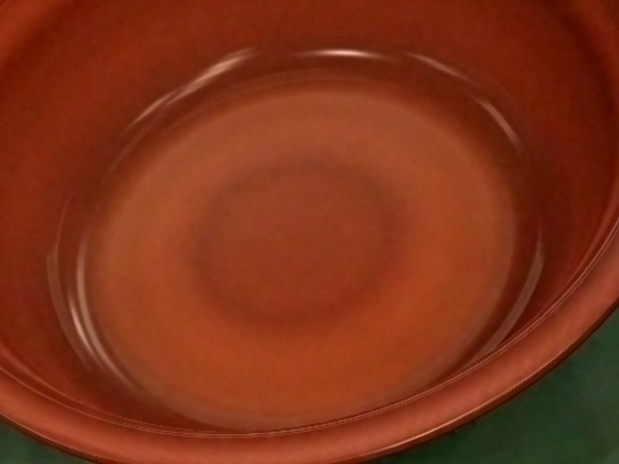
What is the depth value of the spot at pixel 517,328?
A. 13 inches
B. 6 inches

A.

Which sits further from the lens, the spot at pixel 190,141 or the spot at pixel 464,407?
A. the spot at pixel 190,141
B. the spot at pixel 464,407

A.

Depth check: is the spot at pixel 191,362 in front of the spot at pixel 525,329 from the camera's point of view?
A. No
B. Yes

A.

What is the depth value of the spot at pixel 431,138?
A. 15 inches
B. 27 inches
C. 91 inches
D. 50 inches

A.

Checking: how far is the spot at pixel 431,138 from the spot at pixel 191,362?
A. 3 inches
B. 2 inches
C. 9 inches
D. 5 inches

A.

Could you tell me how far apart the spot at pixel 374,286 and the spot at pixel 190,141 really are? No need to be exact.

2 inches.

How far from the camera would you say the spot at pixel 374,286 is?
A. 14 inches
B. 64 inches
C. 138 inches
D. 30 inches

A.

